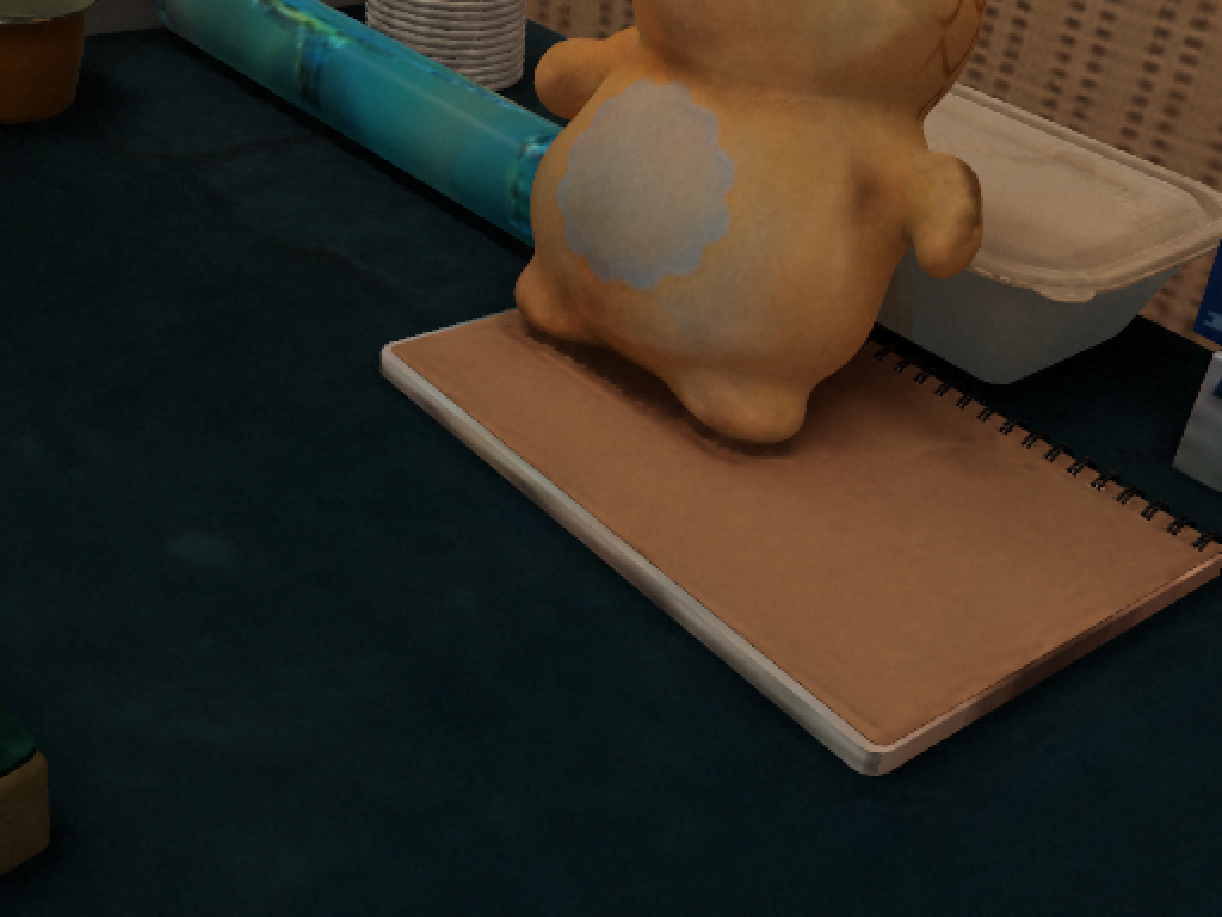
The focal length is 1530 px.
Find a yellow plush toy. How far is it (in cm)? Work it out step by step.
Position in the image: (719, 115)
Edge pixels: (530, 215), (983, 224)
Apparent span = sqrt((983 - 530)^2 + (224 - 215)^2) = 453 px
Physical span: about 13.7 cm
Distance from the camera = focal length * physical span / apparent span = 1530 * 13.7 / 453 = 46.3 cm
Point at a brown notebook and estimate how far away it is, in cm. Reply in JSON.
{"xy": [791, 562], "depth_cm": 41.0}
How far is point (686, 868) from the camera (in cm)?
33.0
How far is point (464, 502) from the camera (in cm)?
43.3
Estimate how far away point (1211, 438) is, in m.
0.48
